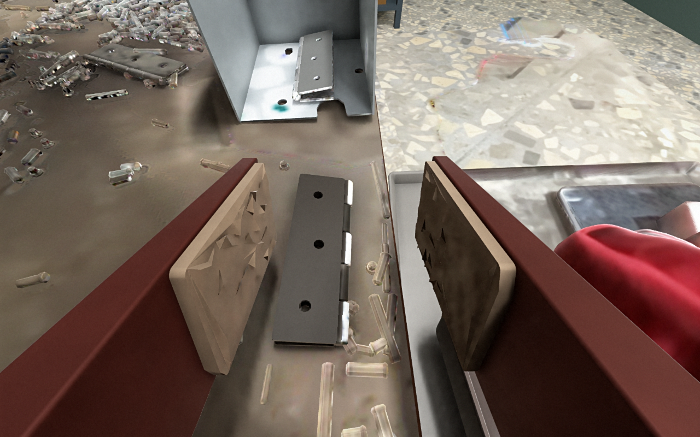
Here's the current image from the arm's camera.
<question>Exceeds 0.04 m in width: the dark grey metal hinge @ (322,212)? Yes or no?</question>
<answer>no</answer>
<question>Can you tell how far the silver hinge @ (139,65) is from the camera?</question>
<answer>0.154 m</answer>
<question>Tell me the distance between the camera and the dark grey metal hinge @ (322,212).</question>
<answer>0.097 m</answer>
